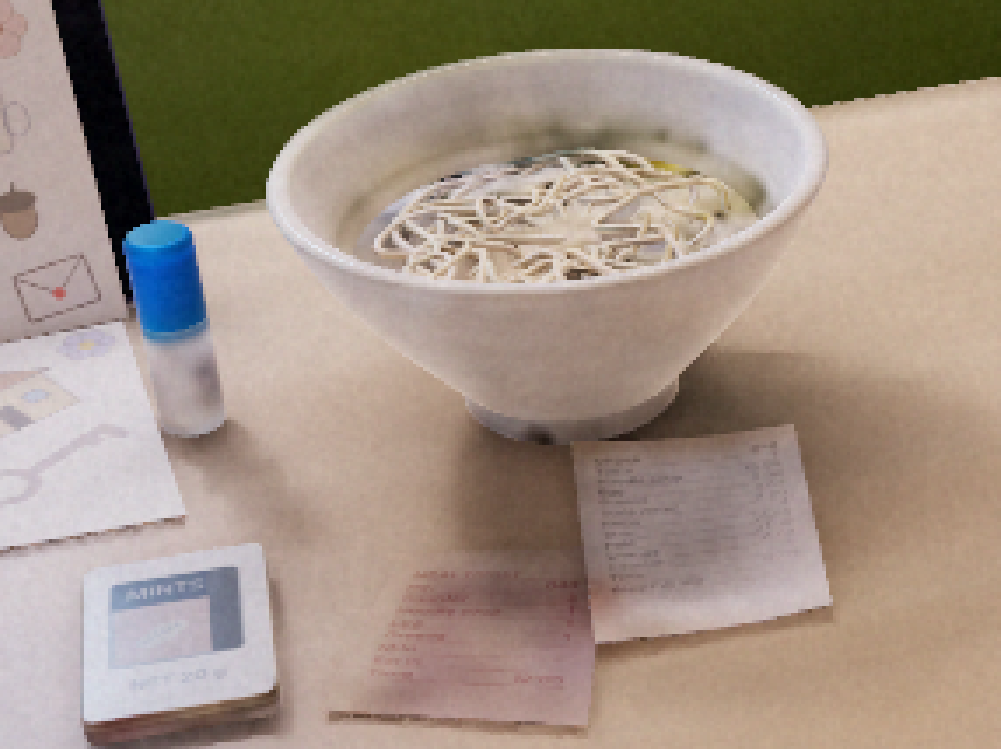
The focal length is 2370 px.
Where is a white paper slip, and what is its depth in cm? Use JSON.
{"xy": [649, 572], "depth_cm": 82.2}
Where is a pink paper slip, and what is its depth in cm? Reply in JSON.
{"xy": [512, 614], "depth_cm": 80.6}
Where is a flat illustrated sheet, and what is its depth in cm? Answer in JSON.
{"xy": [89, 428], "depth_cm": 91.4}
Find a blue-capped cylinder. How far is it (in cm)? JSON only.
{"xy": [190, 386], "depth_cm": 89.8}
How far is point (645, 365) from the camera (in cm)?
85.2
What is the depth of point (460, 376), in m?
0.853
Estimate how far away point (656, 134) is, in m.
0.957
